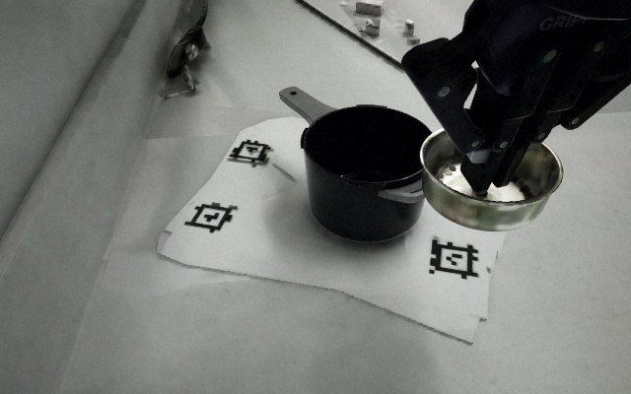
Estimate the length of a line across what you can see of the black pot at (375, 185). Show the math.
Real span ≈ 12.6 cm
Opposite edges: (333, 233), (361, 104)
Apparent span = √((361 - 333)² + (233 - 104)²) = 132 px
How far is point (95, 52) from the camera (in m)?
0.489
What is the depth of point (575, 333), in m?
0.371
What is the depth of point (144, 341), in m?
0.375
